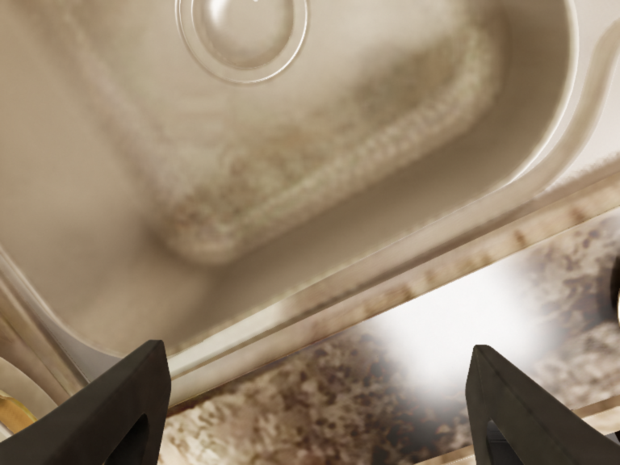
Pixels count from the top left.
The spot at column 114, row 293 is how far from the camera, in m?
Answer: About 0.393 m from the camera.
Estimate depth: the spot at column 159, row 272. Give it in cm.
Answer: 43.6 cm or so.
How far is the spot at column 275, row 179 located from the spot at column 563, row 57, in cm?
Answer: Somewhere around 26.4 cm.
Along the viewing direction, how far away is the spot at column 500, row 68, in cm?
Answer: That's 37.9 cm.
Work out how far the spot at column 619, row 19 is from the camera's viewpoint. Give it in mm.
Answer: Estimated at 233 mm.
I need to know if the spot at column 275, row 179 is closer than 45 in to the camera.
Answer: Yes.
